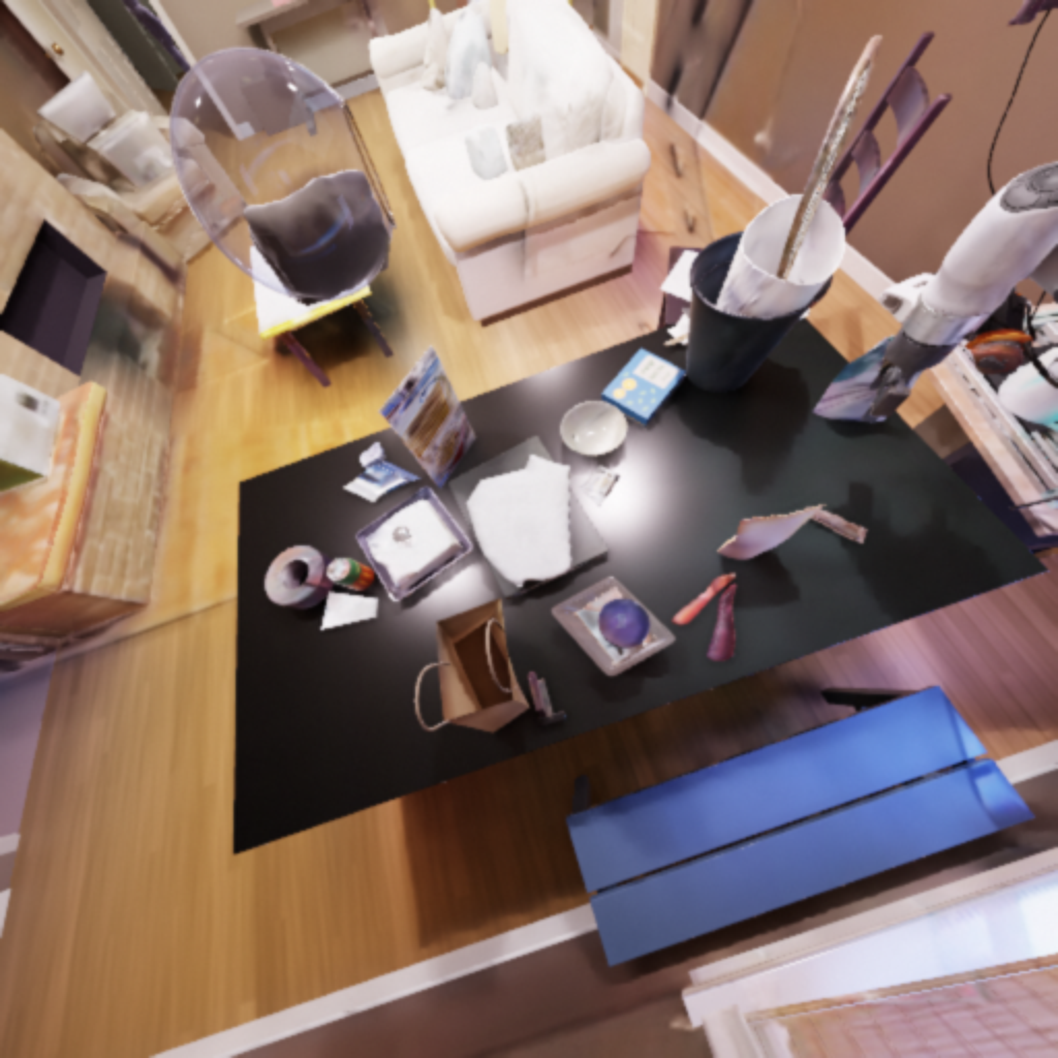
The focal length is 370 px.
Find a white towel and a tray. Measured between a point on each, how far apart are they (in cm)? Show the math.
White towel: at (534, 494), depth: about 91.0 cm
Tray: at (463, 540), depth: about 92.7 cm
Difference across the image: about 21.1 cm
Depth difference = 92.7 - 91.0 = 1.7 cm
Straight-line distance = sqrt(difference across the image^2 + depth difference^2) = sqrt(21.1^2 + 1.7^2) = 21.2 cm
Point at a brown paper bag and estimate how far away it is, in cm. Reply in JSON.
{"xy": [470, 658], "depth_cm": 83.3}
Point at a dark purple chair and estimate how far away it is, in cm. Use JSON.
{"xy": [906, 94], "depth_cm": 104.1}
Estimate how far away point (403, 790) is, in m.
0.755
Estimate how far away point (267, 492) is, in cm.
110.3
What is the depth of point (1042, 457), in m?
0.788
